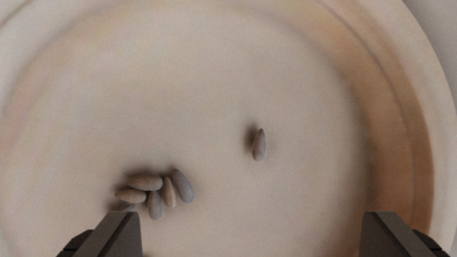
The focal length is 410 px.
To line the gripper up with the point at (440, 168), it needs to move 2.9 in right.
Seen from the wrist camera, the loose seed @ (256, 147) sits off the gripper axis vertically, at 0.4 in up.
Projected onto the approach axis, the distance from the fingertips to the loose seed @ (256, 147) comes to 2.6 in.
